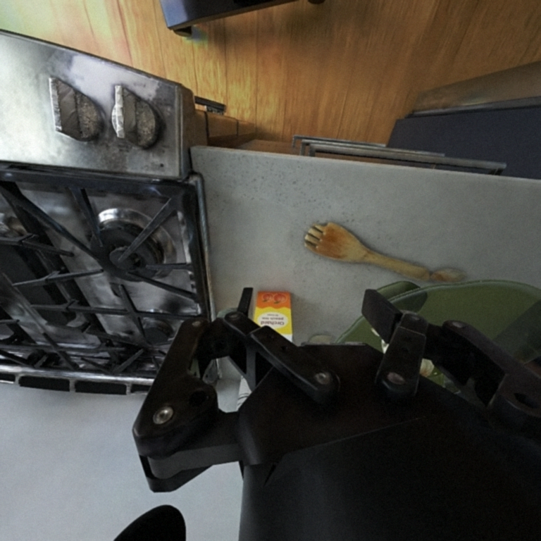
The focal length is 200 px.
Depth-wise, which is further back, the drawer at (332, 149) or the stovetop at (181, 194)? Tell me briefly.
I'd go with the drawer.
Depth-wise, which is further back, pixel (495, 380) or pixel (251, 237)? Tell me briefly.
I'd go with pixel (251, 237).
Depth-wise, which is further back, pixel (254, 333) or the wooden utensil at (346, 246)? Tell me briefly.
I'd go with the wooden utensil at (346, 246).
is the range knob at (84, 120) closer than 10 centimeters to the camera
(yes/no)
No.
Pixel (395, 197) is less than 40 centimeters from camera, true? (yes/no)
Yes.
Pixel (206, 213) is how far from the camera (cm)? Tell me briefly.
Depth: 32.9 centimeters.
